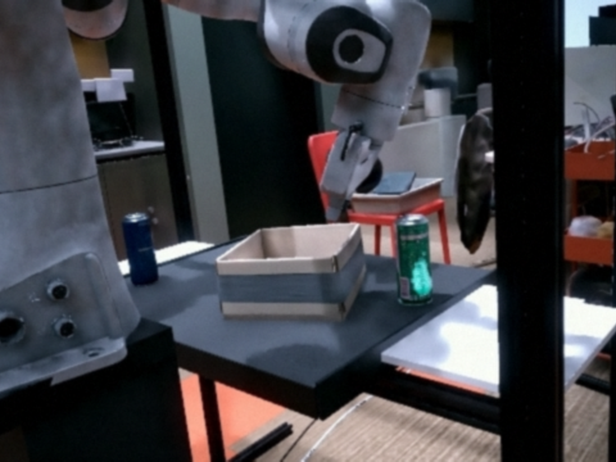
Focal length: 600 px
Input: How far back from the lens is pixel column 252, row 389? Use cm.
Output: around 77.3 centimeters
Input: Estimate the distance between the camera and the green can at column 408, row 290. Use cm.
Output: around 90.7 centimeters
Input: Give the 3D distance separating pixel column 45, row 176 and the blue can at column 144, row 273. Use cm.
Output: around 70.2 centimeters
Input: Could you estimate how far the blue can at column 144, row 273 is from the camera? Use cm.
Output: around 114.3 centimeters
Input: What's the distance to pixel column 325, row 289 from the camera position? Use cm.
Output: around 87.1 centimeters
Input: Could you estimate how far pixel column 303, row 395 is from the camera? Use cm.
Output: around 70.9 centimeters
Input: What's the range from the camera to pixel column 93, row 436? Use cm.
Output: around 49.0 centimeters
